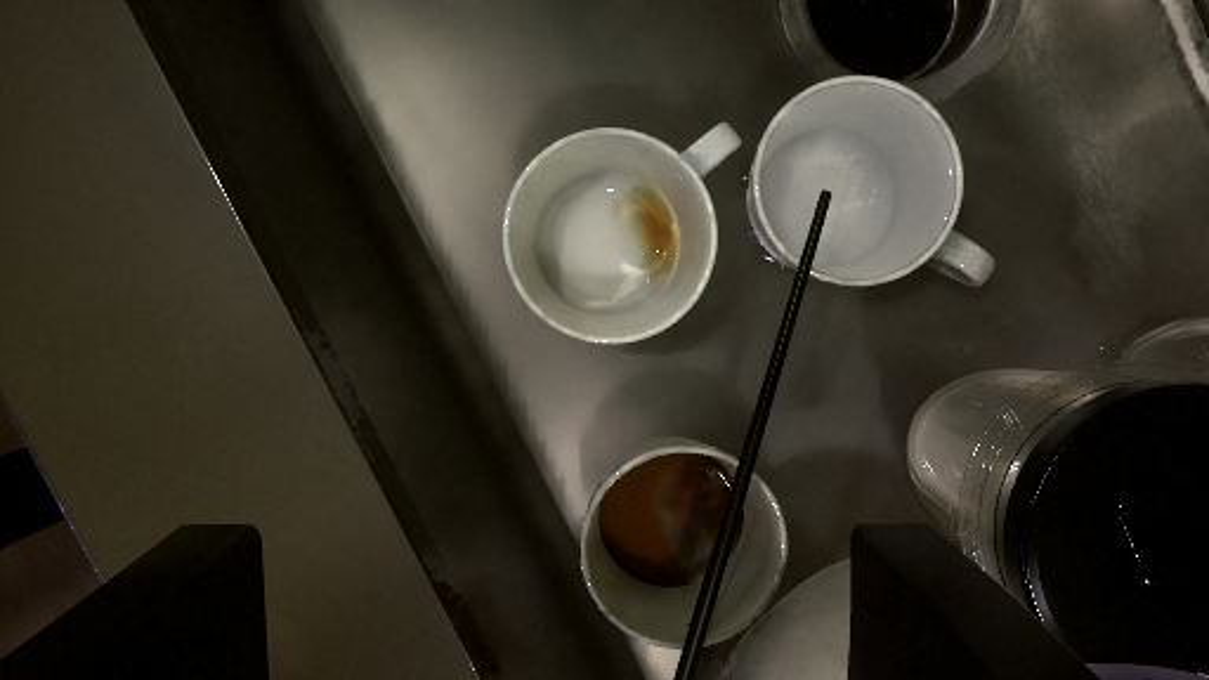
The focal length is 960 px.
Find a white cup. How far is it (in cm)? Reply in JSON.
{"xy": [603, 237], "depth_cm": 46.5}
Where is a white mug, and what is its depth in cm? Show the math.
Location: (917, 192)
Endpoints: (744, 180), (962, 180)
Size in pixels = 962 − 744 = 218 px
Physical size ≈ 9.2 cm
Depth = focal length × physical size / size in pixels = 960 × 9.2 / 218 = 40.5 cm
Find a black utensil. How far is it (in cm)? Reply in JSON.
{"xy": [742, 468], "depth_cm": 40.1}
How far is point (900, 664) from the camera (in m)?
0.08
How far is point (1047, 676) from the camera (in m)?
0.06
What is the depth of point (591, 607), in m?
0.48
